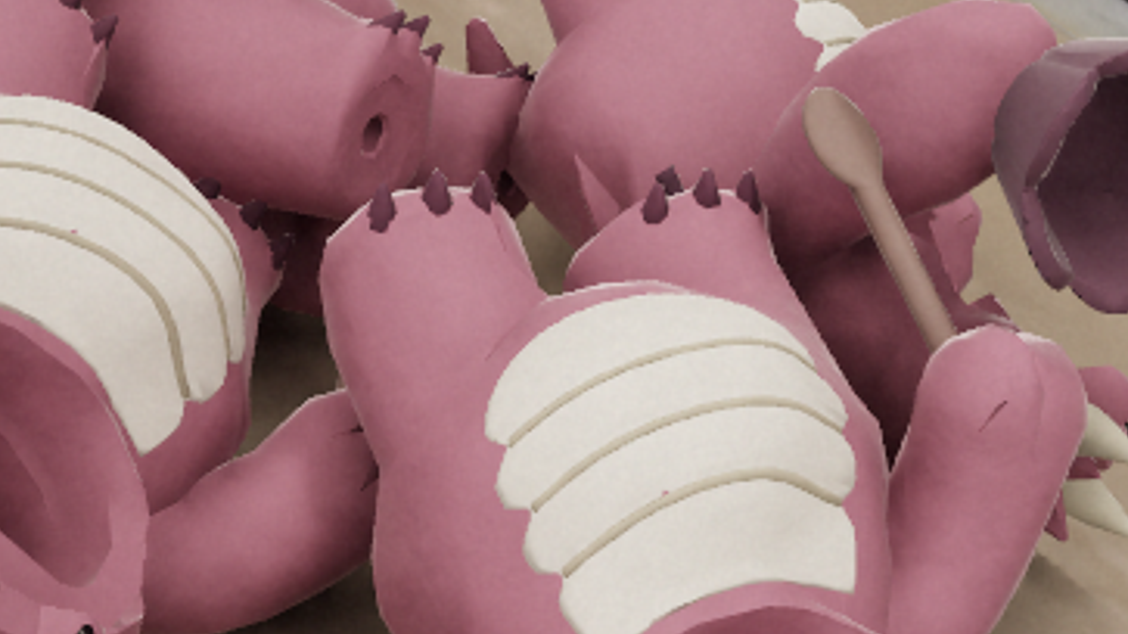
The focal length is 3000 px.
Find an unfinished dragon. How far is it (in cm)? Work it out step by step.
Location: (703, 598)
Opposite edges: (372, 576), (1022, 576)
Size in the image = 1022 - 372 = 650 px
Actual size ≈ 5.1 cm
Distance from the camera = focal length × actual size / size in the image = 3000 × 5.1 / 650 = 23.5 cm
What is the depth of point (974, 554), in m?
0.236
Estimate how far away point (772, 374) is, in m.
0.228
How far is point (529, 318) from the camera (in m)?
0.232
